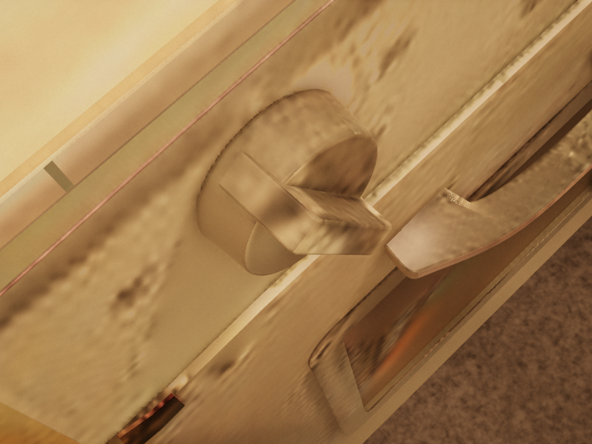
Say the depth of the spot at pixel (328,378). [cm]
30.7 cm
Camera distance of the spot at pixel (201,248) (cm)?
16.7 cm
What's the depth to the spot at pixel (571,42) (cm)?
24.3 cm
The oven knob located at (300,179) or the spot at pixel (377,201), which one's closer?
the oven knob located at (300,179)
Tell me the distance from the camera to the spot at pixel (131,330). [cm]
16.9 cm
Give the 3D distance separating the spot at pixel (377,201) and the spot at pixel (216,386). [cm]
7.0 cm
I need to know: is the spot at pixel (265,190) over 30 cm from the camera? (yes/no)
no
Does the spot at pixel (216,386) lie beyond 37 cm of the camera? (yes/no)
no
